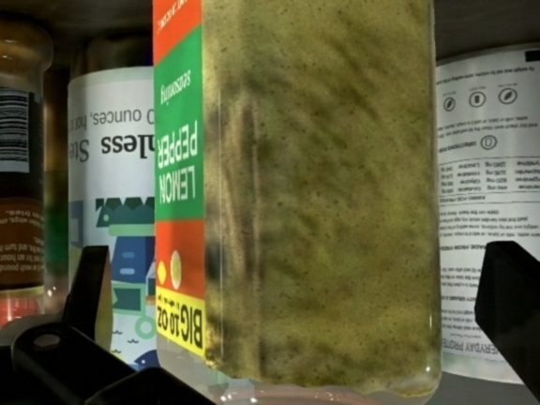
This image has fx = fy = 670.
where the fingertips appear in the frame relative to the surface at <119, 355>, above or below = Above.
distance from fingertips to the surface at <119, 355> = 10.2 centimetres.
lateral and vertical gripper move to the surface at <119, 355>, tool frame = 4.8 centimetres left, 6.8 centimetres down.
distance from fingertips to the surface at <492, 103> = 16.8 centimetres.
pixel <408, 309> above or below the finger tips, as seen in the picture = Below.
